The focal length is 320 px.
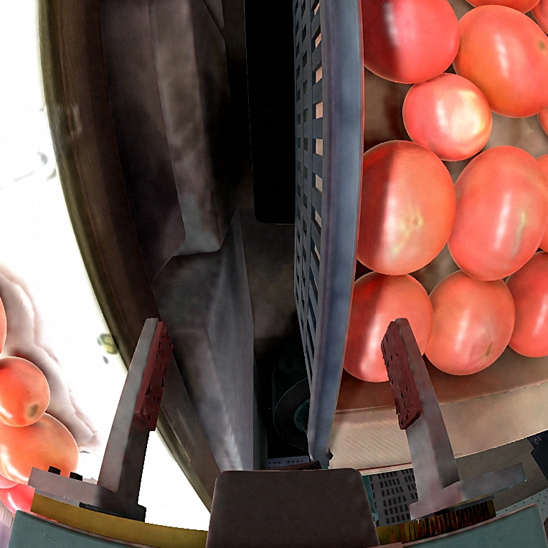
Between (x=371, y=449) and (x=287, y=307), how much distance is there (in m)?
0.915

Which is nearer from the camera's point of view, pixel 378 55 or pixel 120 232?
pixel 378 55

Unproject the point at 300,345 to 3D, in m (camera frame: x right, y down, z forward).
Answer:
(0.091, 0.247, 1.081)

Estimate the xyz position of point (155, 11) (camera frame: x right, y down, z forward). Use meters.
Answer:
(-0.185, -0.423, 0.364)

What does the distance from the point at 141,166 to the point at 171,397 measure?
0.265 m

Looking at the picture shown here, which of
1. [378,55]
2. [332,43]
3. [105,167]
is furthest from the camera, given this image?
[105,167]

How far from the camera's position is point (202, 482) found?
0.316 metres

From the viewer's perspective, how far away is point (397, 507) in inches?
39.39

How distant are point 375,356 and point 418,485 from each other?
14.4 cm

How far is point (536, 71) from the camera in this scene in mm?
131

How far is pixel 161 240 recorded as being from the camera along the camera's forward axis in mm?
395

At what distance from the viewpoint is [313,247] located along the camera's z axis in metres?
0.262

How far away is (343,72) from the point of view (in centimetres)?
10.8

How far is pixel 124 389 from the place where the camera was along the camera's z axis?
0.093 metres

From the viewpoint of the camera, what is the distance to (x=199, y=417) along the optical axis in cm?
40.9

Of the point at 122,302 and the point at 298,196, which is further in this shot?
the point at 298,196

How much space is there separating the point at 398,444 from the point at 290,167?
1.037 ft
